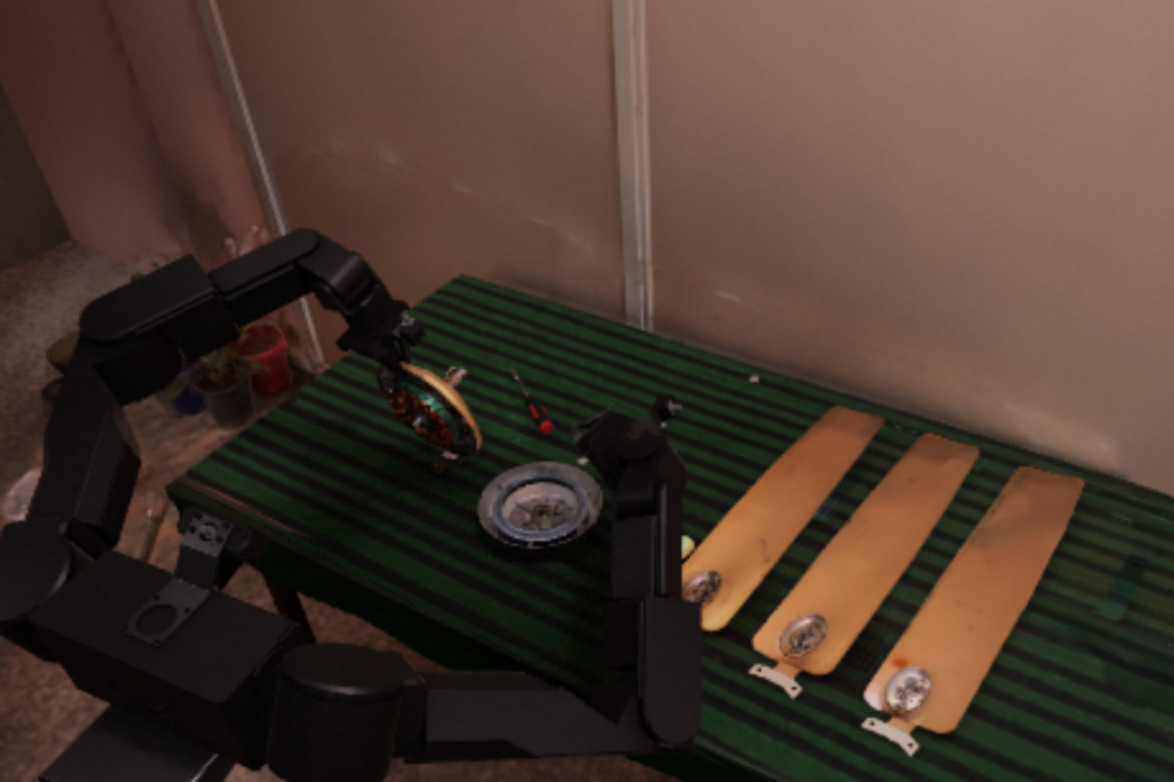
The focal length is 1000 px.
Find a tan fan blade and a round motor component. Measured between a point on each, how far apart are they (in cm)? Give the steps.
Tan fan blade: at (970, 614), depth ~ 142.9 cm
Round motor component: at (457, 434), depth ~ 153.3 cm
Offset across the image ~ 79.7 cm
Depth offset = 153.3 - 142.9 = 10.4 cm
Straight-line distance = sqrt(offset across the image**2 + depth offset**2) = sqrt(79.7**2 + 10.4**2) = 80.4 cm
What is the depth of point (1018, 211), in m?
1.490
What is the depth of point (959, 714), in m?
1.287
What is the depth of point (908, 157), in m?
1.547
